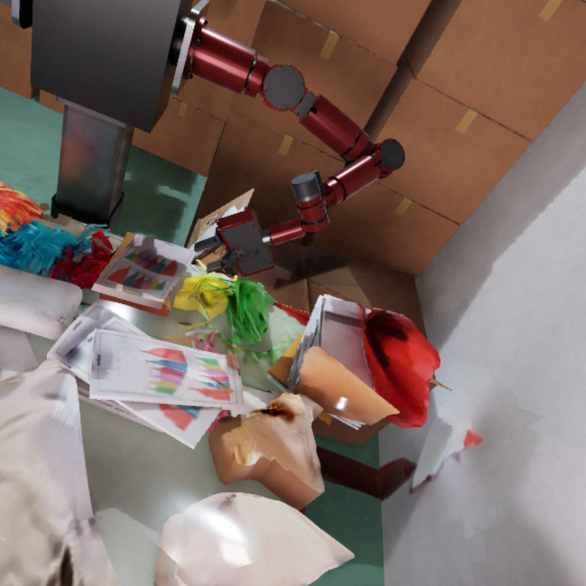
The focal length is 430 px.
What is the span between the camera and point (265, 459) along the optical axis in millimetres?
803

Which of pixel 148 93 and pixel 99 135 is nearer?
pixel 148 93

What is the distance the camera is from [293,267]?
1859mm

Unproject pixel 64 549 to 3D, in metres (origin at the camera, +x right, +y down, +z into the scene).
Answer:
(-0.313, 0.352, 0.591)

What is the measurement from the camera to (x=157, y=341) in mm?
850

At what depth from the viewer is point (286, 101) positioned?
996 millimetres

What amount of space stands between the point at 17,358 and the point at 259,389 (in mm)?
500

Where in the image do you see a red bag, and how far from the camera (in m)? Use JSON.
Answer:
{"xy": [403, 373], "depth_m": 1.012}

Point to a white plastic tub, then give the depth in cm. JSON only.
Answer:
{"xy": [6, 294], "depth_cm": 82.9}

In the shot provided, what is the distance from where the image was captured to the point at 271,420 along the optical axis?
2.797ft

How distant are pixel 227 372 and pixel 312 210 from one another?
15.44 inches

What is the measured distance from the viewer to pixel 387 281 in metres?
2.10

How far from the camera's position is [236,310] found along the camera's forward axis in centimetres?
110.5

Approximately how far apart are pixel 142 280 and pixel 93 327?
19.9cm

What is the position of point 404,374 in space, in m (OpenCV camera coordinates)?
(0.261, 0.191, 1.010)

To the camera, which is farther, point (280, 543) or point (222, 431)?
point (222, 431)

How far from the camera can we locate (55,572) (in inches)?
22.59

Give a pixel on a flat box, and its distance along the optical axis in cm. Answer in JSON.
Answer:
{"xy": [143, 255], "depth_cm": 106.4}

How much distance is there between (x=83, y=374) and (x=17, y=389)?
0.322 feet
